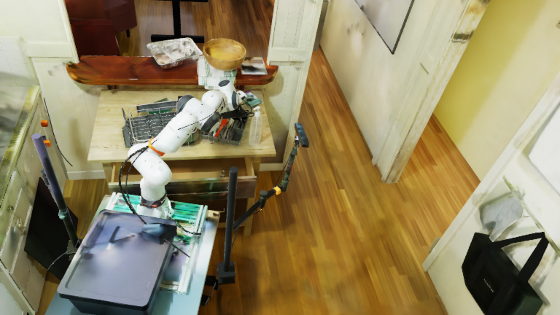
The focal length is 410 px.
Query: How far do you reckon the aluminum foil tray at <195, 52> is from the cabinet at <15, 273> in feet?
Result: 6 ft
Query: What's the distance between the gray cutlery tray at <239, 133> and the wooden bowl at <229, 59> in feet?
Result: 2 ft
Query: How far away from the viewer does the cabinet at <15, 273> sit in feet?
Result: 7 ft
